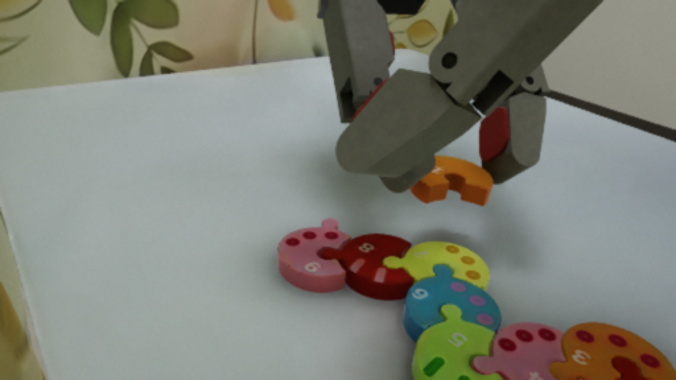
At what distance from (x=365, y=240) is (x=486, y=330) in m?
0.094

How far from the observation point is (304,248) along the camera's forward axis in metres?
0.309

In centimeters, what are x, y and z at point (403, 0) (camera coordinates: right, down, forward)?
(4.7, -13.7, 37.3)

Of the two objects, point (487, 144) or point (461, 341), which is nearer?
point (461, 341)

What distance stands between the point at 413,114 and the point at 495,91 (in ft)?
0.123

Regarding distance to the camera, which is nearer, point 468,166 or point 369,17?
point 369,17

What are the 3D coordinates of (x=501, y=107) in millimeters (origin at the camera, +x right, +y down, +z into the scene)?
(101, -51, 317)

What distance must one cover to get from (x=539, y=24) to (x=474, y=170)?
0.162 m

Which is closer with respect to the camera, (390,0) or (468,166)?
(468,166)

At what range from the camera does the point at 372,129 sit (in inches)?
7.90

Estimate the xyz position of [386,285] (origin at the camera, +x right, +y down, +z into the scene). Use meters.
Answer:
(0.027, 0.053, 0.286)

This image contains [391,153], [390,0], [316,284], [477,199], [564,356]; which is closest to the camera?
[391,153]

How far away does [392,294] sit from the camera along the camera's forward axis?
28.9 cm

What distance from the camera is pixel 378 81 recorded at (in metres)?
0.291

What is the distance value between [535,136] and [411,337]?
143mm

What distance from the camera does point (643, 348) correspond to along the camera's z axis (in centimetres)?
25.5

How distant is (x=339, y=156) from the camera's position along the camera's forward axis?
0.684ft

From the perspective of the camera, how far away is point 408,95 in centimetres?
19.3

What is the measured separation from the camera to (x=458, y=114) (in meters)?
0.193

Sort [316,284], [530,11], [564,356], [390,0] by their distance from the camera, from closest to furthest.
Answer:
[530,11]
[564,356]
[316,284]
[390,0]

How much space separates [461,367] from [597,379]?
0.206ft

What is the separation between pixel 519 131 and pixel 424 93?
0.465ft

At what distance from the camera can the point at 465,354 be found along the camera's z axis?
0.795ft
